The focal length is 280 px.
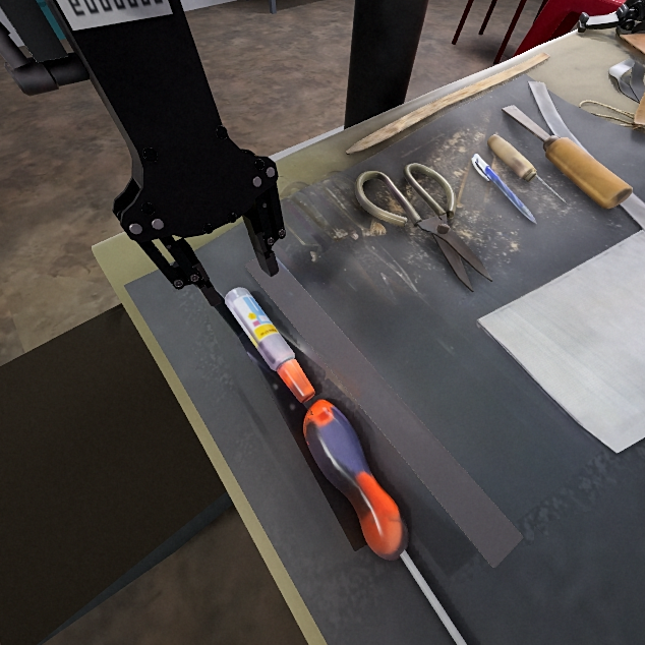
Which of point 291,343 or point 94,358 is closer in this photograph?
point 291,343

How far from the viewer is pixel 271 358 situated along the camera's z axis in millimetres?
242

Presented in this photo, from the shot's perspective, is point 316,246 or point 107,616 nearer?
point 316,246

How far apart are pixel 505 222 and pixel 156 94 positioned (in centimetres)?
39.7

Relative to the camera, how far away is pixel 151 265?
308 mm

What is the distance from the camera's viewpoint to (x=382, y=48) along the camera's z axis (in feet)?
1.65

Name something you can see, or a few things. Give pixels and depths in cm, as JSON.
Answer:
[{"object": "wood handled chisel", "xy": [575, 158], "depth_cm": 38.2}, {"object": "scissors", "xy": [447, 244], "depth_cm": 32.1}, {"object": "beige wooden strip", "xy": [385, 133], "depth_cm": 41.7}, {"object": "wood handled awl", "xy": [520, 166], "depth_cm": 39.4}]

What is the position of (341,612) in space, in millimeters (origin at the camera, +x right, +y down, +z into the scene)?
(13, 192, 184)

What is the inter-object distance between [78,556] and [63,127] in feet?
5.91

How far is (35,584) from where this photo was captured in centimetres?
30.8

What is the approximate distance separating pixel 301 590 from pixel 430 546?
9.4 centimetres

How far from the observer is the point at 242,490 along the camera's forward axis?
0.719 ft

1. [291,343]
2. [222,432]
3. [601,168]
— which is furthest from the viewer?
[601,168]

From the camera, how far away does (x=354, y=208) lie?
13.97 inches

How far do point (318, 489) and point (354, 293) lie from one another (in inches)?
7.11

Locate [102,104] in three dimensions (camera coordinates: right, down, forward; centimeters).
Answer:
(-112.0, -111.0, 140.3)

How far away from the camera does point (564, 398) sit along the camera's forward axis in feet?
0.78

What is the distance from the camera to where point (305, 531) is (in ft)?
0.67
